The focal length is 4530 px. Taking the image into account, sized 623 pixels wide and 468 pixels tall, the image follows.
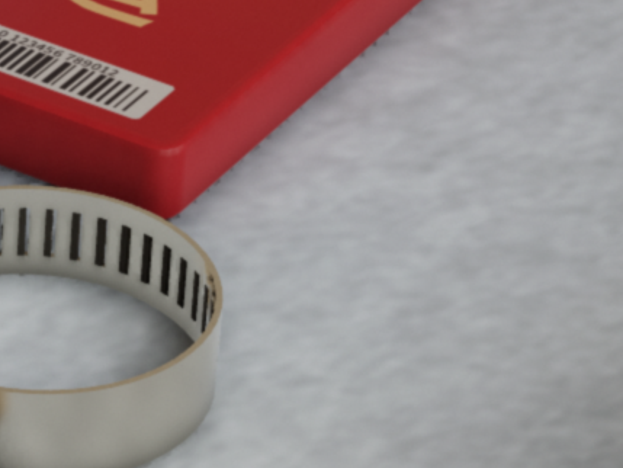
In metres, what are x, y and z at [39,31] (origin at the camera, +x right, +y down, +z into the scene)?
(-0.027, -0.020, 0.447)

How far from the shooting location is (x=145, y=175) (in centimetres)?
43.2

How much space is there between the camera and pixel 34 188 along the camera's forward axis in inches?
16.57

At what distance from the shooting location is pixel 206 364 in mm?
404

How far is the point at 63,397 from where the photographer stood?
393 mm

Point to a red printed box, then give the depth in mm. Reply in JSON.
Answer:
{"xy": [218, 32], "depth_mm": 449}

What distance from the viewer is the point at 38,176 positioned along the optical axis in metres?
0.439

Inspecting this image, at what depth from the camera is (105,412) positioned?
0.396 metres

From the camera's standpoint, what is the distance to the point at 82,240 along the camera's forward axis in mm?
423

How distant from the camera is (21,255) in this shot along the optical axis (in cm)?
42.5
